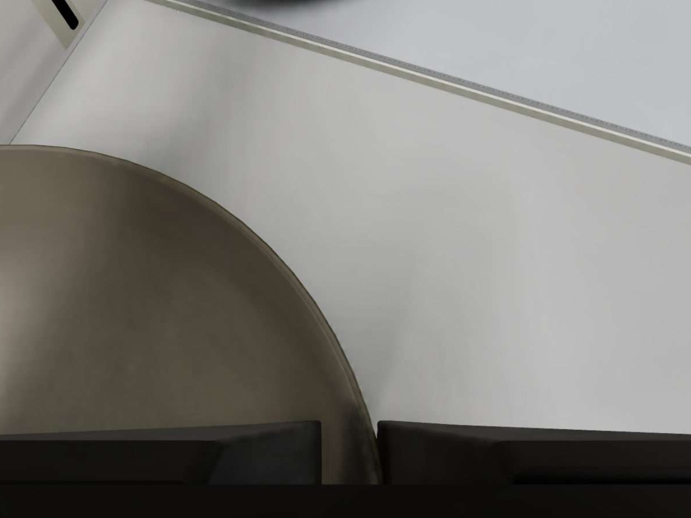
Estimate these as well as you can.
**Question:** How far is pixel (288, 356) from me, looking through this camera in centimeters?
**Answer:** It's about 12.3 cm away.

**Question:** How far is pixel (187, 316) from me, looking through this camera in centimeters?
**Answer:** It's about 13.6 cm away.

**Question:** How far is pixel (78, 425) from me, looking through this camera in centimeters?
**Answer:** It's about 14.4 cm away.

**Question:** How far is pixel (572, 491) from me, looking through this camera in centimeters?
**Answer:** It's about 3.6 cm away.

